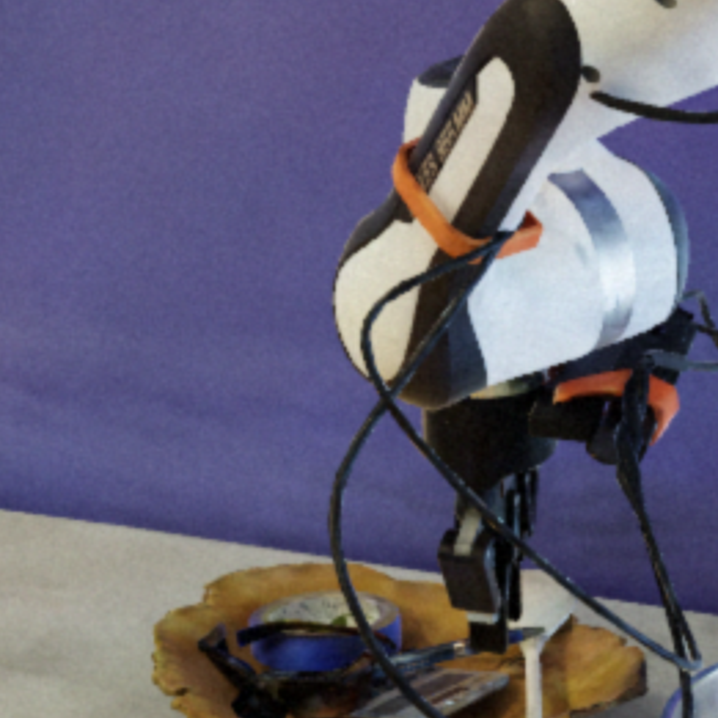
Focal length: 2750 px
### Say which is nearer to the lens: point (546, 64) or point (133, 455).
point (546, 64)

### So how far away from us is point (97, 708) in this picture? I need it in m. A rough figure will do. Just the number.
1.8

### What's the range from the camera to point (403, 595)? I need it in m. A rough figure will do. Just the number.
1.8

### how far is point (455, 628) from point (133, 455) in real life
I need it in m. A rough figure will do. Just the number.
0.3

### Can you tell how far point (455, 628) is from the camera? I need it in m. A rough figure will do. Just the number.
1.8

### Distance of point (26, 493) from the lens? I need it in m. A rough figure will do. Just the number.
2.0

### Depth of point (182, 78) from the viewer? I need it in m. A rough figure will do. Just the number.
1.9

### How far apart are point (26, 493) and point (97, 708) in real space, point to point? I need it in m. A rough figure will do. Just the number.
0.3

